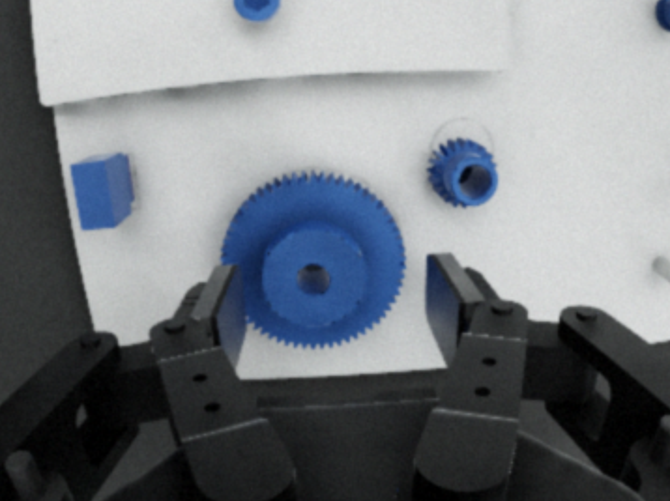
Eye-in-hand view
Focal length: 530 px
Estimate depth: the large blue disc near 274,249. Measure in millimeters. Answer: About 162mm.
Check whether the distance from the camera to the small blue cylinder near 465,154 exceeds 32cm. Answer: No.
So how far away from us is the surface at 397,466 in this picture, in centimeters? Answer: Approximately 7.0cm.
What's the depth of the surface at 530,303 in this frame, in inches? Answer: The camera is 7.7in from the surface at 530,303.
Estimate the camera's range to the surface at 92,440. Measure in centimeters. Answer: 10.2cm.
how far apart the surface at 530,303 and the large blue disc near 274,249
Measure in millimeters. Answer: Roughly 102mm.
